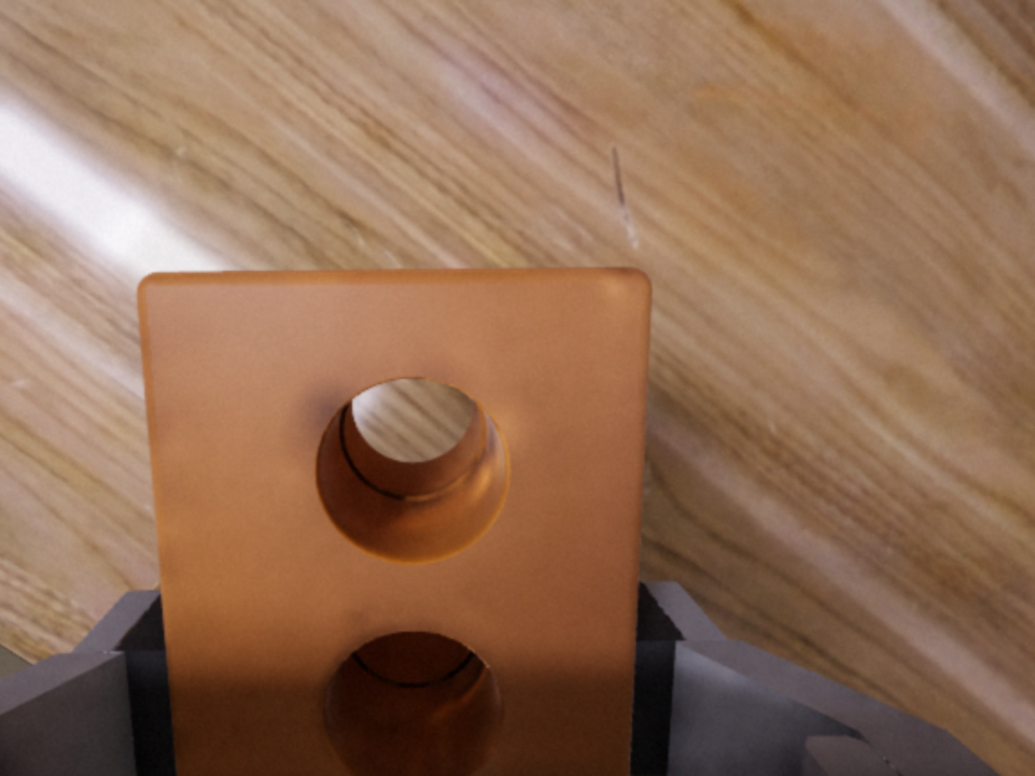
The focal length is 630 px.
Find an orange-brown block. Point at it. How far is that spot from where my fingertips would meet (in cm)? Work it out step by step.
Where the fingertips would meet: pixel (405, 627), depth ≈ 9.2 cm
Orange-brown block: pixel (327, 648), depth ≈ 7.0 cm
Ahead = object depth − fingertip depth = 7.0 − 9.2 = -2.2 cm
Right of the fingertips ≈ -0.8 cm
Down from the fingertips ≈ -0.6 cm
Total distance = √(ahead² + right² + down²) = √((-2.2)² + (-0.8)² + (-0.6)²) = 2.4 cm
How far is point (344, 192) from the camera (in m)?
0.227
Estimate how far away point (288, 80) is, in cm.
22.1
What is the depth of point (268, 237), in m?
0.227
